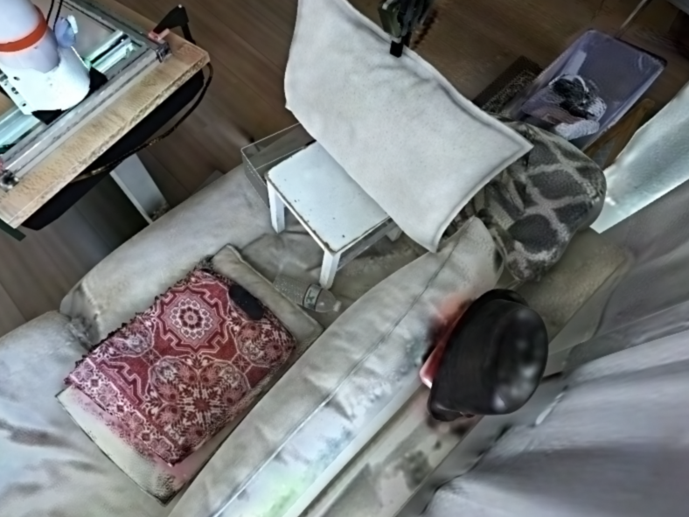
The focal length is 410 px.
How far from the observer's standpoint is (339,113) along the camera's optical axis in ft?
2.74

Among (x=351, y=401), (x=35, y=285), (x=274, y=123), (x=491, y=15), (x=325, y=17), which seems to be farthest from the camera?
(x=491, y=15)

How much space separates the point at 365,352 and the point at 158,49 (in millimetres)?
858

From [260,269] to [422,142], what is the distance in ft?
2.09

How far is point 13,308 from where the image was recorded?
4.858ft

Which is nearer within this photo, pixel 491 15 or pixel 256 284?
pixel 256 284

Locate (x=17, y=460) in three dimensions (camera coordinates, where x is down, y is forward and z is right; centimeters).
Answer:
(48.7, 96.9, -78.9)

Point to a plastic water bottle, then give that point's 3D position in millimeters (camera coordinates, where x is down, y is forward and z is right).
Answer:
(310, 294), at (96, 1107, -92)

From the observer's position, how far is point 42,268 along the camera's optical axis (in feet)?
5.08

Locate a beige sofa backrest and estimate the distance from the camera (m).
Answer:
[337, 388], 0.736 m

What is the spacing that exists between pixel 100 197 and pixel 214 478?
1432 millimetres

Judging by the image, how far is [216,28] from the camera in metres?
2.12

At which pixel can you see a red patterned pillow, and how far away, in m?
(194, 352), 0.976 m

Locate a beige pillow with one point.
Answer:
(435, 170)

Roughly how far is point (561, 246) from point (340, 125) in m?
0.52

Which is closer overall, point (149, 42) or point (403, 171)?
point (403, 171)

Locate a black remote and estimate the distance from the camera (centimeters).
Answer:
(237, 291), 103.2 centimeters

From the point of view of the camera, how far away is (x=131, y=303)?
1.09m

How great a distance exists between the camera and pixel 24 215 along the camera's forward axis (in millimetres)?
833

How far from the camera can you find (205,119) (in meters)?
1.88

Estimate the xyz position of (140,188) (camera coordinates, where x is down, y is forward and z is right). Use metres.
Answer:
(-0.215, 1.231, -0.626)

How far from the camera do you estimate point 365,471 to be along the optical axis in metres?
0.72
